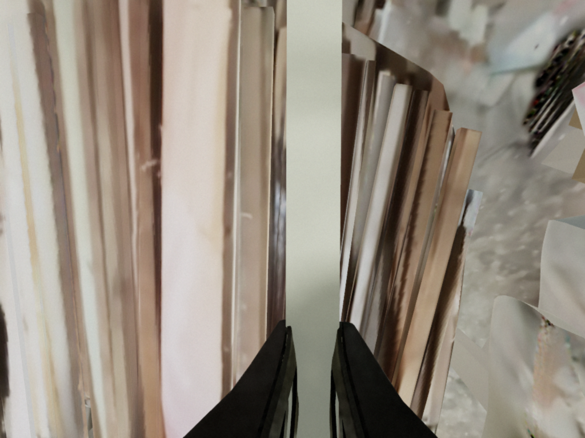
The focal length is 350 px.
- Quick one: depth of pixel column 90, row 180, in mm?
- around 240 mm
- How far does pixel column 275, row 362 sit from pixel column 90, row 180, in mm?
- around 223 mm
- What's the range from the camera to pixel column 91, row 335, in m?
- around 0.247 m
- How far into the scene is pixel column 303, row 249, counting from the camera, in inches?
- around 3.5 in
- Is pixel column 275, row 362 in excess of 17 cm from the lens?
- no
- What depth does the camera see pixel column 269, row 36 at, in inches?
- around 9.4 in
